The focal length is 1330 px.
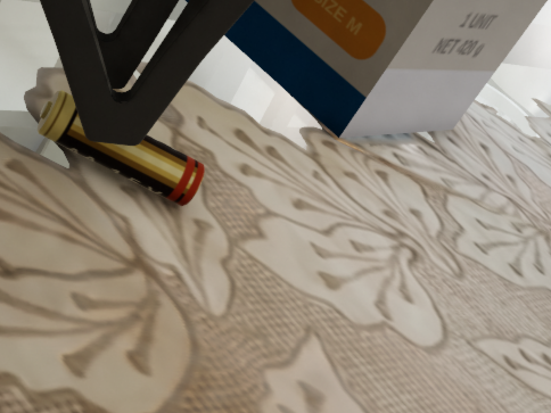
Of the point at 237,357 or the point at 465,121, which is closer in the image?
the point at 237,357

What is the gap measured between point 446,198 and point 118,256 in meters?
0.214

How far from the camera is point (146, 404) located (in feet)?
1.014

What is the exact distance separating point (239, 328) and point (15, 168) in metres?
0.074

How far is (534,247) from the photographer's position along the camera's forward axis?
550mm

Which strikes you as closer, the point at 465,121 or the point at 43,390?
the point at 43,390

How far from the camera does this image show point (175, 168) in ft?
1.274

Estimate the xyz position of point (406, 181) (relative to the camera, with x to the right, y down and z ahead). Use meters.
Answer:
(0.052, -0.010, 0.526)

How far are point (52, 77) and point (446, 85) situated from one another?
0.675 ft

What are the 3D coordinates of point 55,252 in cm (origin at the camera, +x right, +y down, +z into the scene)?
(-5.6, 1.2, 33.8)

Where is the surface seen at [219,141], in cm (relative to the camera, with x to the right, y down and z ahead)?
(-1.9, -2.2, 45.1)

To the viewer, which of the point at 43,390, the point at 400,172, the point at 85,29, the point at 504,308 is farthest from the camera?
the point at 400,172

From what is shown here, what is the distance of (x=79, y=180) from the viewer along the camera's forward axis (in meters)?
0.375

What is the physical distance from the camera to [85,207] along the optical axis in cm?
36.5

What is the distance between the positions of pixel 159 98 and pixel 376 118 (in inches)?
7.71

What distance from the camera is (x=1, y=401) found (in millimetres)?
281

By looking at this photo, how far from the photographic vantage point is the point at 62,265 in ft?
1.099

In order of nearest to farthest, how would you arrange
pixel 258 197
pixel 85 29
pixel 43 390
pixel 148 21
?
1. pixel 43 390
2. pixel 85 29
3. pixel 148 21
4. pixel 258 197

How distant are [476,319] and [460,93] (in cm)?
15.5

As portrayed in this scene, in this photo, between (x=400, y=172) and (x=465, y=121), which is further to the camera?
(x=465, y=121)

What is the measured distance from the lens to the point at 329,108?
1.698 ft

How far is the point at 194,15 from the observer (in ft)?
1.083
